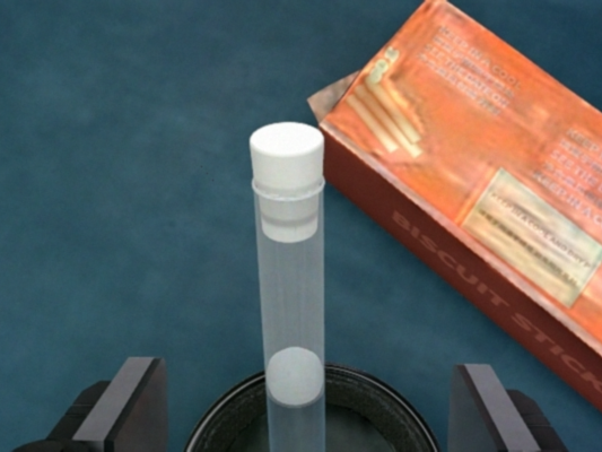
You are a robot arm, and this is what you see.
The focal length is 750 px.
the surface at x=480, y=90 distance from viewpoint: 32.0 cm
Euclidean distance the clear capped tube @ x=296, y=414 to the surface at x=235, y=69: 20.8 cm
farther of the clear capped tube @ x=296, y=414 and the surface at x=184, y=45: The surface at x=184, y=45
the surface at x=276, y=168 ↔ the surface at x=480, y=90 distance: 16.4 cm
